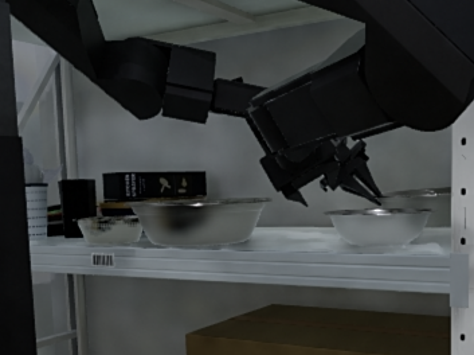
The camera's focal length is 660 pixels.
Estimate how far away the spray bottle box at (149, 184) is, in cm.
151.2
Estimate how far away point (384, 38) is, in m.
0.57
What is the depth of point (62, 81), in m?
1.75
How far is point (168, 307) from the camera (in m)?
1.71
